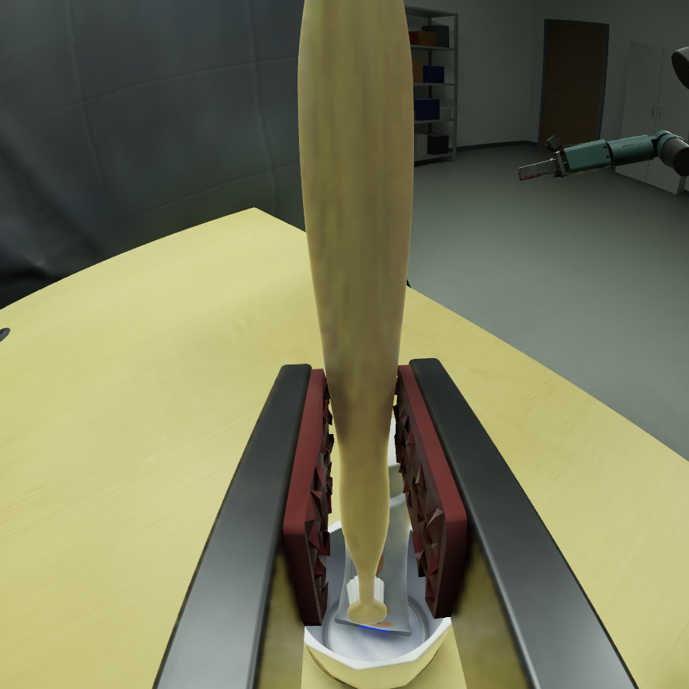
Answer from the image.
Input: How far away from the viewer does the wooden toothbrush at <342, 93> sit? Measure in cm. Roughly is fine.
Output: 4cm.
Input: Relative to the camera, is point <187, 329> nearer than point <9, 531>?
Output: No.
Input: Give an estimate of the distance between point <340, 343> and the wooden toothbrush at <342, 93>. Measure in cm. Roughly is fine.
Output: It comes to 3cm.
